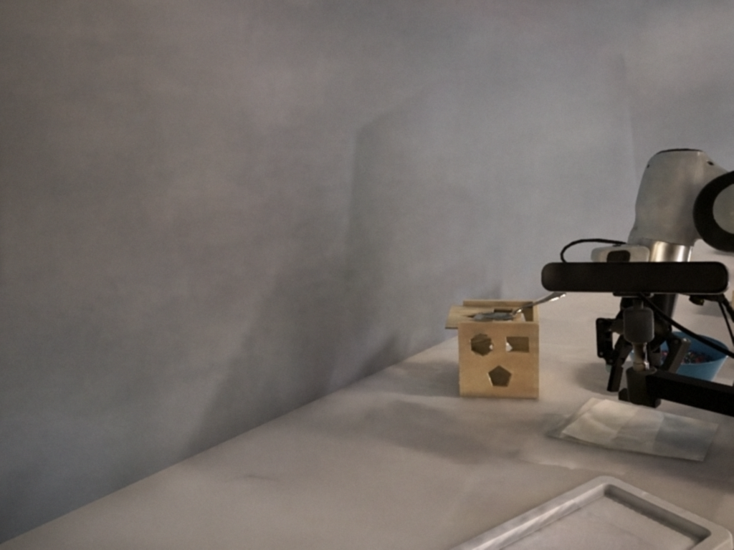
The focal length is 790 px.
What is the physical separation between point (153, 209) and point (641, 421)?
835 mm

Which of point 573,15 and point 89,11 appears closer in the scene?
point 89,11

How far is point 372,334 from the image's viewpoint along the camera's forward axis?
152.3cm

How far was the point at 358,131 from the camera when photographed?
1.418 metres

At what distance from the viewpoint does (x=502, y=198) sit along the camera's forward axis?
1.789m

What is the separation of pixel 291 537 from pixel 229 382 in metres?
0.336

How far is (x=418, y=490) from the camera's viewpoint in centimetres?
110.8

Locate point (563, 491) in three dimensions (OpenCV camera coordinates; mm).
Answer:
(271, 299, 1087)

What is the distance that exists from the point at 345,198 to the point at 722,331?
87.4 cm

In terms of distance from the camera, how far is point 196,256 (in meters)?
1.197

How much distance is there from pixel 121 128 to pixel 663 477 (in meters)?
0.898

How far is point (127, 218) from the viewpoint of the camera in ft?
3.619

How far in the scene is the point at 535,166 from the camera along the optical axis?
187.4cm

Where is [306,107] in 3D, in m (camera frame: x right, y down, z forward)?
(-0.101, -0.281, 1.319)

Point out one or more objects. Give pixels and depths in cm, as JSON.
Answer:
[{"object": "wooden shape sorter cube", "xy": [521, 379], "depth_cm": 138.0}, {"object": "metal spoon", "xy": [494, 315], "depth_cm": 141.5}, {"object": "white paper towel", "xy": [629, 425], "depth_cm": 126.8}]

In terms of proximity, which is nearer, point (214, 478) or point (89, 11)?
point (89, 11)

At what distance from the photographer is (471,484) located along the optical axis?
1118 mm

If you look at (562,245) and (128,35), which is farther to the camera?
(562,245)
